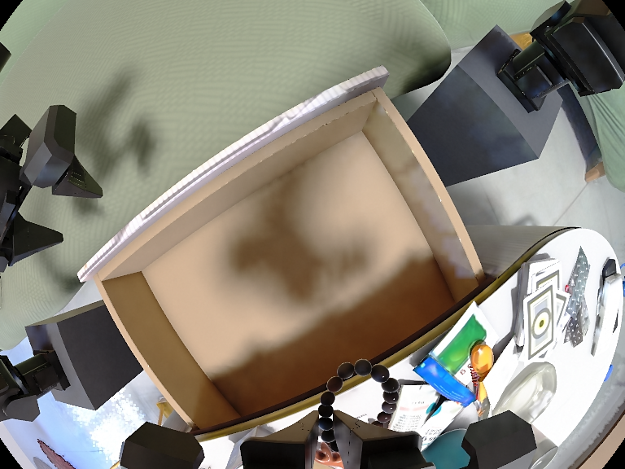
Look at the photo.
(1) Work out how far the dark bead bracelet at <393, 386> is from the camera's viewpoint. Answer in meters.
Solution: Roughly 0.13 m.
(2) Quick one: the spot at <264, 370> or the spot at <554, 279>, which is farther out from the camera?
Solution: The spot at <264, 370>.
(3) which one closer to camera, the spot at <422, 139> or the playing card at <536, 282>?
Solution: The playing card at <536, 282>.
